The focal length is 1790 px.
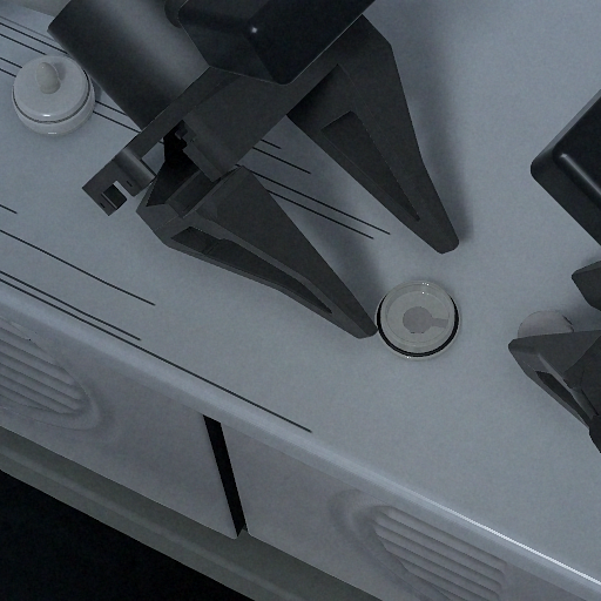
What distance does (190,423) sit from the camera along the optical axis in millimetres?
767

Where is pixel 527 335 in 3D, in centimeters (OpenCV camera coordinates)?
(7.7, 1.2, 61.1)

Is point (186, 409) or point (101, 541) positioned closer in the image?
point (186, 409)

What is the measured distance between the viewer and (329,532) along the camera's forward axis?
2.711 ft

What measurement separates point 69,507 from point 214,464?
0.290 m

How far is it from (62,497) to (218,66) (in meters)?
0.490

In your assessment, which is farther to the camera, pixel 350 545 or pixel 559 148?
pixel 350 545

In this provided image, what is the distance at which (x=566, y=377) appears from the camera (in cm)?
52.1

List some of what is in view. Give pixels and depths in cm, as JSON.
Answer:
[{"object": "knobbed off-white disc", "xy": [60, 105], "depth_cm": 64.6}]

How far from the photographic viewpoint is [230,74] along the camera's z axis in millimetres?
561

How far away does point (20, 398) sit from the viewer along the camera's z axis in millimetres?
885

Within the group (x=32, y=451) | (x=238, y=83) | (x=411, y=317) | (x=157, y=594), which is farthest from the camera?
(x=157, y=594)

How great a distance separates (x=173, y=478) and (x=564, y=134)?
43.7cm

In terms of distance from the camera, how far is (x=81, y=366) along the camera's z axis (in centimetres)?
77.3

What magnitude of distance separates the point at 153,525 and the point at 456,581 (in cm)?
19.7

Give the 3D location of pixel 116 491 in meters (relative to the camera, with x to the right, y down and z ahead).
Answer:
(-0.096, 0.100, 0.941)

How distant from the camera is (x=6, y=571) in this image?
3.489 ft

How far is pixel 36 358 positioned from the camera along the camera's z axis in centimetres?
81.1
